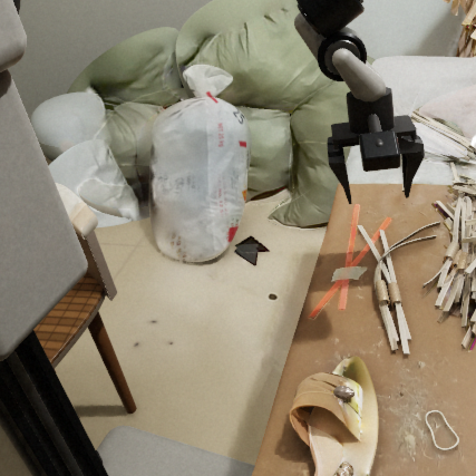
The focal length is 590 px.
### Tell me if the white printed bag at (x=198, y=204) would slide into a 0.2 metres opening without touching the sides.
No

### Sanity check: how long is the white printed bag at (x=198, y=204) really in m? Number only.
0.69

